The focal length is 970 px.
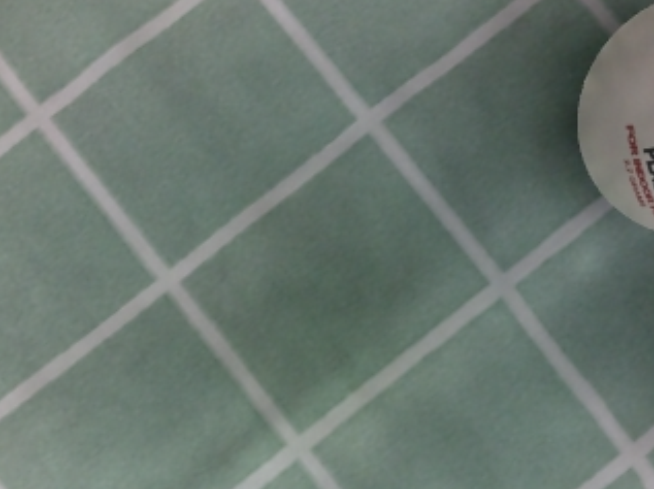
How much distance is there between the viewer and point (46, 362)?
17.8 centimetres

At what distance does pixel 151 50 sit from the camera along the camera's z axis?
0.187 m

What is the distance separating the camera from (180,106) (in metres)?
0.185

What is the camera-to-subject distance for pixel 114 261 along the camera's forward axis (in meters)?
0.180

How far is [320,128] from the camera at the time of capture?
7.27 inches

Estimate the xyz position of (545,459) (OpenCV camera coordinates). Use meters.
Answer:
(0.040, 0.039, 0.175)

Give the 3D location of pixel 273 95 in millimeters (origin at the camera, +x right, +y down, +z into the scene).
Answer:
(-10, -28, 185)

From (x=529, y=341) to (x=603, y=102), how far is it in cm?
4.6

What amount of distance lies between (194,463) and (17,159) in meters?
0.066

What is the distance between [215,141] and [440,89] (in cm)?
4.3

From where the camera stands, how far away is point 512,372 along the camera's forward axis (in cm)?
17.7

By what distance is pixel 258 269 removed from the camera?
0.180 metres

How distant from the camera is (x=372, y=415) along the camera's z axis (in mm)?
174

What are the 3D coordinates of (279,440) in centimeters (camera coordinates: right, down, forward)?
(-0.9, 3.5, 17.2)

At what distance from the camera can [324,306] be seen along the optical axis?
178 millimetres

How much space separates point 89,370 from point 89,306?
0.012m
